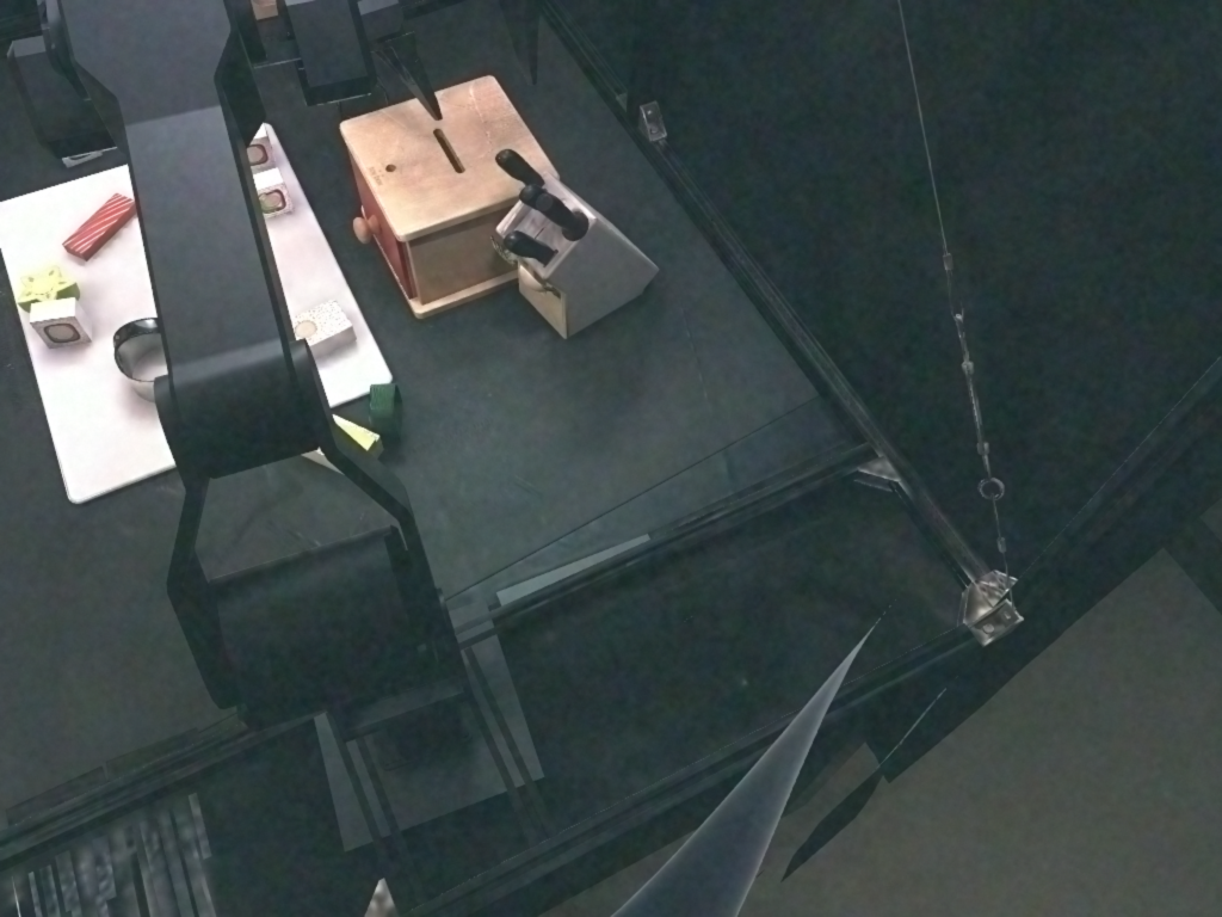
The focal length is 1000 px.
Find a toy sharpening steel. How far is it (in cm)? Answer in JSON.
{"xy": [566, 220], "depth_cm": 77.5}
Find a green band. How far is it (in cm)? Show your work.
Location: (383, 397)
Edges: (385, 383), (385, 440)
Size in pixels = 440 − 383 = 57 px
Real size ≈ 4.8 cm
Depth = focal length × real size / size in pixels = 1000 × 4.8 / 57 = 84.2 cm
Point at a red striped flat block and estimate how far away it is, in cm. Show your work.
Location: (122, 213)
Edges: (72, 254), (130, 198)
Size in pixels = √((130 − 72)² + (254 − 198)²) = 81 px
Real size ≈ 7.7 cm
Depth = focal length × real size / size in pixels = 1000 × 7.7 / 81 = 95.1 cm
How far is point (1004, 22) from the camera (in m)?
0.56
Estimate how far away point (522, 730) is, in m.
0.71
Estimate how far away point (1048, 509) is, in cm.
69.7
